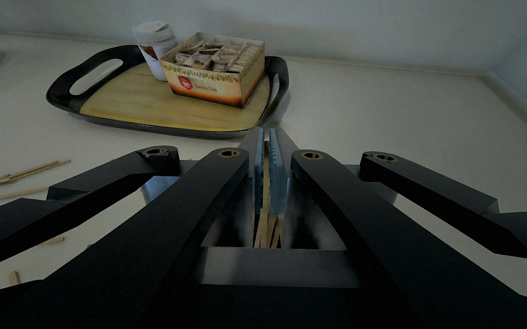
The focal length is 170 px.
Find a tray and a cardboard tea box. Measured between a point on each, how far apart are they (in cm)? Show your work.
Tray: at (152, 110), depth ≈ 33.9 cm
Cardboard tea box: at (196, 80), depth ≈ 31.3 cm
Gap across the image ≈ 11.1 cm
Depth gap = 33.9 - 31.3 = 2.6 cm
Straight-line distance = √(gap across the image² + depth gap²) = √(11.1² + 2.6²) = 11.4 cm
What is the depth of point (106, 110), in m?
0.34
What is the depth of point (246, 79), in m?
0.32
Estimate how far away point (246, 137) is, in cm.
8.3
